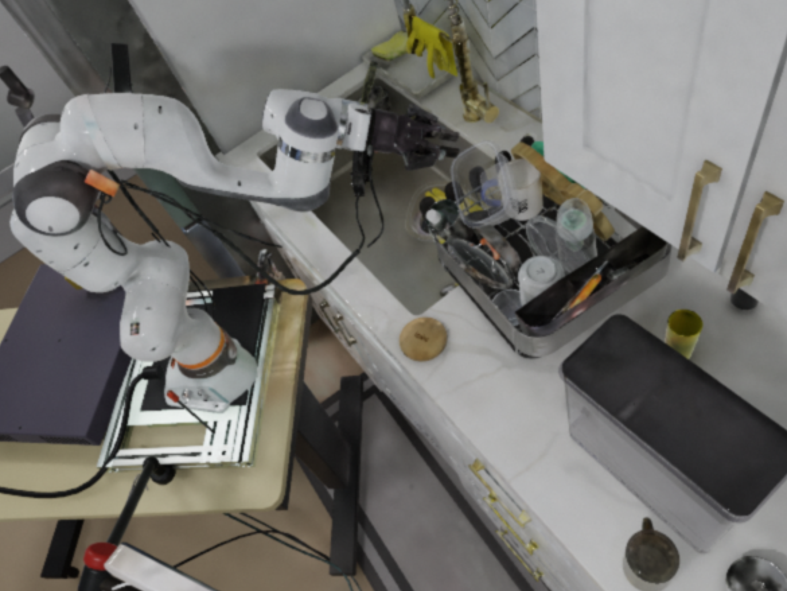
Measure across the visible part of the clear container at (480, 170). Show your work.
Actual size ≈ 11.3 cm
Edges: (454, 191), (513, 176)
Size in the image = √((513 − 454)² + (191 − 176)²) = 61 px
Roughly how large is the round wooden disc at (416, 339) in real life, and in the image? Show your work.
Actual size ≈ 9.5 cm
Edges: (399, 339), (447, 339)
Size in the image = 447 − 399 = 48 px
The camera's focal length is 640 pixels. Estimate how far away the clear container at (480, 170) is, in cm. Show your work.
Distance from the camera = focal length × actual size / size in the image = 640 × 11.3 / 61 = 118.6 cm
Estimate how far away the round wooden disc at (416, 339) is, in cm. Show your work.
Distance from the camera = focal length × actual size / size in the image = 640 × 9.5 / 48 = 126.7 cm
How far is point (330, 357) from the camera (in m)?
2.403
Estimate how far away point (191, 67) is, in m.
1.526
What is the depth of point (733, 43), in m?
0.568
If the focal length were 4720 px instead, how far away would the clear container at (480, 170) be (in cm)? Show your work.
Distance from the camera = focal length × actual size / size in the image = 4720 × 11.3 / 61 = 874.4 cm
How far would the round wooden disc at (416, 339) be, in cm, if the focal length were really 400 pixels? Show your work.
Distance from the camera = focal length × actual size / size in the image = 400 × 9.5 / 48 = 79.2 cm
